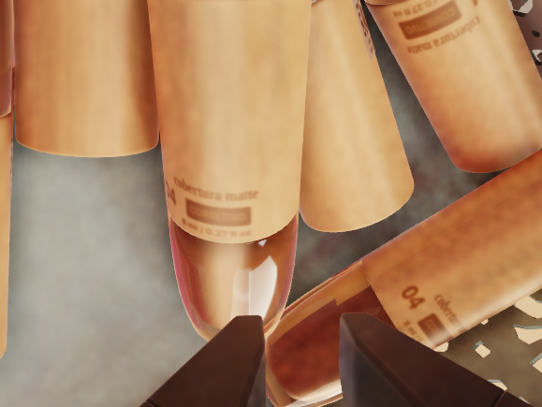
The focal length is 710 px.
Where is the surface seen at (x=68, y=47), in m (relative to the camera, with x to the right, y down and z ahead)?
(-0.035, -0.027, 0.122)

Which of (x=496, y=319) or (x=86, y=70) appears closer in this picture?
(x=86, y=70)

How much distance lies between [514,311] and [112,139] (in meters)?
0.104

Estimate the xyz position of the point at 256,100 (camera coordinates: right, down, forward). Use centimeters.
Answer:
(-0.2, -1.7, 11.8)

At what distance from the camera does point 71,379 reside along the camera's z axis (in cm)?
17.2

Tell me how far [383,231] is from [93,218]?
0.079 m

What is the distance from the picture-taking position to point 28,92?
0.127 metres

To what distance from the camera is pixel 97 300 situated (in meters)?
0.168

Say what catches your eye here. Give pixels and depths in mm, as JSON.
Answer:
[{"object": "cream capped tube", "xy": [249, 280], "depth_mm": 145}]

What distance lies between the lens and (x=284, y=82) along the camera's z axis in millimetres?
119

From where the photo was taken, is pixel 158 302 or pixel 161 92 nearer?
pixel 161 92

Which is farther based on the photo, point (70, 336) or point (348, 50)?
point (70, 336)

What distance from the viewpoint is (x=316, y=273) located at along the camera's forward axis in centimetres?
19.1

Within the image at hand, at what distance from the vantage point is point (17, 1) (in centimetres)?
12.4

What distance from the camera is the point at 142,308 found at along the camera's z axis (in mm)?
174

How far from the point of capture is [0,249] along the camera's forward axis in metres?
0.134
